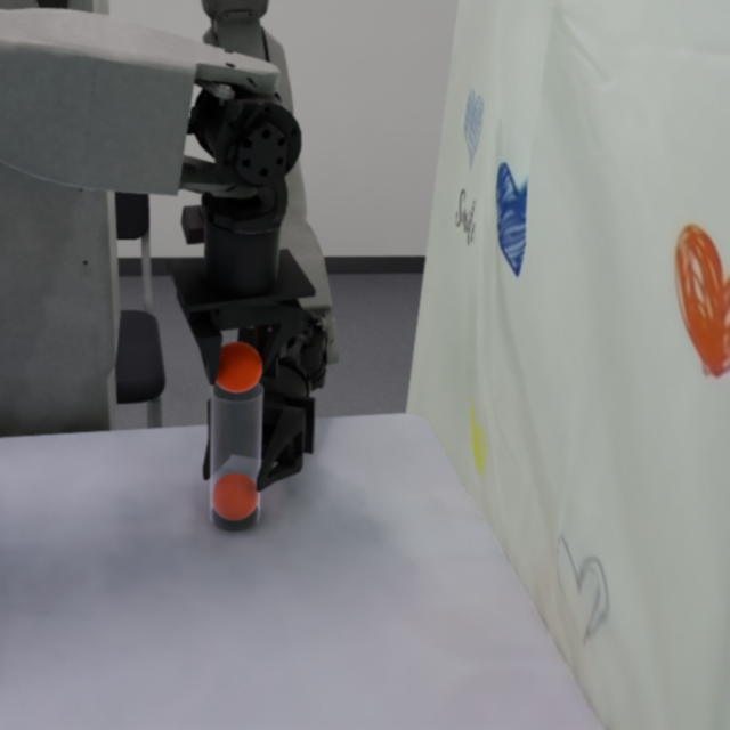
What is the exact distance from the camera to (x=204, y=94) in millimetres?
574

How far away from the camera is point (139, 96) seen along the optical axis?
0.51 meters

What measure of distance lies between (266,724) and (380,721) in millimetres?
79

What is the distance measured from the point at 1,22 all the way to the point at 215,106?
0.14 meters

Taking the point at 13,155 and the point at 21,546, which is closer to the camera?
the point at 13,155

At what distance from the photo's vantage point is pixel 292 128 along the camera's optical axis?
55.8cm

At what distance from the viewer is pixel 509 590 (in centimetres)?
70.7

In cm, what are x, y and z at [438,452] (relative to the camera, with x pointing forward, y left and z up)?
(90.7, -8.1, -9.6)

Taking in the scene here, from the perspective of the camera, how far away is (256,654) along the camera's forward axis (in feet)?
2.02

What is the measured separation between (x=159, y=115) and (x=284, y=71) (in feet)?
1.95

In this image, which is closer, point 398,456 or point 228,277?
point 228,277

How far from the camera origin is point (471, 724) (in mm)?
573

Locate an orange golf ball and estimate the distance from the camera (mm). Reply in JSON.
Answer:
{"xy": [241, 361], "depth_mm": 680}

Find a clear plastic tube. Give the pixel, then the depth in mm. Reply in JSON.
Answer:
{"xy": [235, 410], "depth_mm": 694}

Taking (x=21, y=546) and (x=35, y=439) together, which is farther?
(x=35, y=439)

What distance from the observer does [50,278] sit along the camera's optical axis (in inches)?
33.15

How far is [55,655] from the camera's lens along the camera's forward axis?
1.966ft

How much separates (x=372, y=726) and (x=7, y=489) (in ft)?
1.39

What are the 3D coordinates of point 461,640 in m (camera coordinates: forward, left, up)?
(0.647, -0.076, -0.217)
